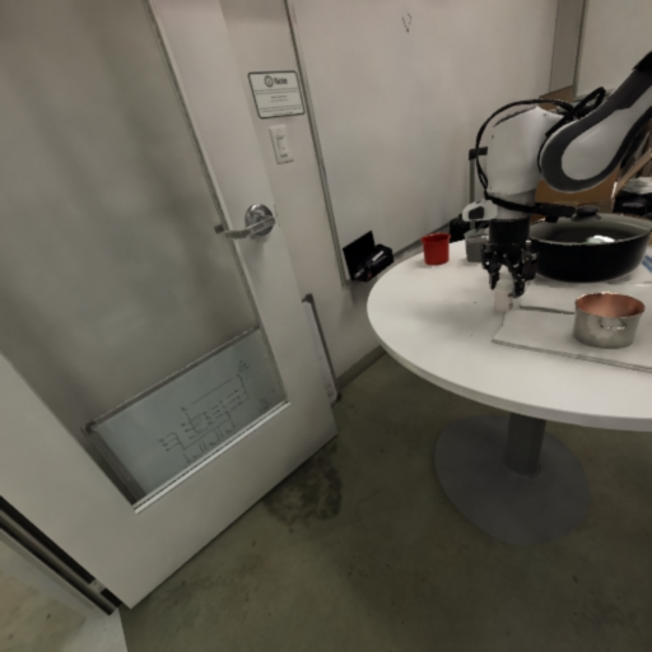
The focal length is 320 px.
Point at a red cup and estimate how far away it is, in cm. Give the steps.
Position in the image: (438, 250)
Edges: (424, 250), (449, 248)
Size in pixels = √((449 − 424)² + (250 − 248)²) = 25 px
Physical size ≈ 7.7 cm
Distance = focal length × physical size ÷ size in pixels = 320 × 7.7 ÷ 25 = 98.6 cm
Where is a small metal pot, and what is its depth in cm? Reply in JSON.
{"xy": [600, 325], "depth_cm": 53.6}
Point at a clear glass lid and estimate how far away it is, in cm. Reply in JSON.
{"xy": [616, 231], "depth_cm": 70.0}
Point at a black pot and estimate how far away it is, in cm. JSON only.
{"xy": [592, 266], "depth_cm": 71.8}
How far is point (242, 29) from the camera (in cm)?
98.3
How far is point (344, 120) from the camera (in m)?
1.290
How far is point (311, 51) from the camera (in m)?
1.130
